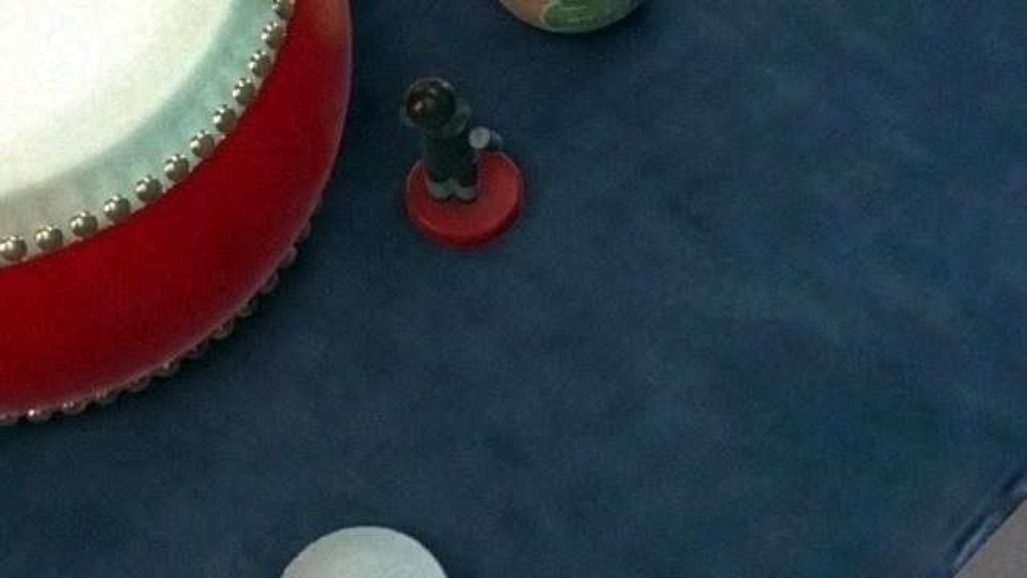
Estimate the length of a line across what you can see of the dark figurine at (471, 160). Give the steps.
Actual size ≈ 3.2 cm
Opposite edges: (415, 165), (508, 158)
Size in pixels = √((508 - 415)² + (165 - 158)²) = 93 px
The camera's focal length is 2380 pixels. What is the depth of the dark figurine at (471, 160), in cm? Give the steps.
Distance = focal length × actual size / size in pixels = 2380 × 3.2 / 93 = 81.9 cm
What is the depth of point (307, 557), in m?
0.72
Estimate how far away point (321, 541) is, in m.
0.72
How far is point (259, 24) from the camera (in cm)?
71.9
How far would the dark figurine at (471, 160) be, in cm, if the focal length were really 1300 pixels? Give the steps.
Distance = focal length × actual size / size in pixels = 1300 × 3.2 / 93 = 44.7 cm
